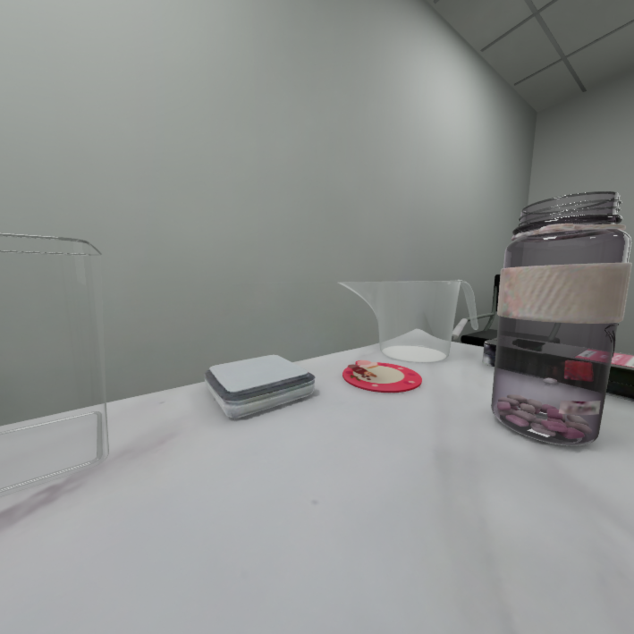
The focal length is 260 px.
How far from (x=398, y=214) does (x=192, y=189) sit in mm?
1183

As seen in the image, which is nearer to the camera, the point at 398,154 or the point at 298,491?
the point at 298,491

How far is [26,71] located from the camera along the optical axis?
706mm

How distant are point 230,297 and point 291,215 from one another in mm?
479

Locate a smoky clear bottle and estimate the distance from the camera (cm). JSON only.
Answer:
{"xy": [567, 375], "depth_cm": 20.3}

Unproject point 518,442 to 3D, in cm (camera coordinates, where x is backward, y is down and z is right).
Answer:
(-22.3, 10.9, 17.5)

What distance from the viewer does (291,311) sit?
125.4 cm

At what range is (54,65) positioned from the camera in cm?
73.4

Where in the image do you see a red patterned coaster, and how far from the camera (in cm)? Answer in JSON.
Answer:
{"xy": [389, 376], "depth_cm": 36.9}

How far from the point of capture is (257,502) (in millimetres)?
164

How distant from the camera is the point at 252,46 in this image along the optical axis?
3.378 feet

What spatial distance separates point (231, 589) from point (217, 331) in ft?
3.353

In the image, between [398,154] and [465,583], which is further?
[398,154]

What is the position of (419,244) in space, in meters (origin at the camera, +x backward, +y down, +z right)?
(-1.764, -0.495, 0.704)

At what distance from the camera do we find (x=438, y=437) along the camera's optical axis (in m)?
0.230

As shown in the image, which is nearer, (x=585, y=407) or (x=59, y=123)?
(x=585, y=407)

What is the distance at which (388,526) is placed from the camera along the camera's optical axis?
0.147 meters

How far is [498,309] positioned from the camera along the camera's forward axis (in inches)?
9.73

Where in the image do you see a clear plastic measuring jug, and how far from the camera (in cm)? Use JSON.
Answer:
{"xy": [419, 333], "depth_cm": 43.0}

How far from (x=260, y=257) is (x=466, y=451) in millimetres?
1066
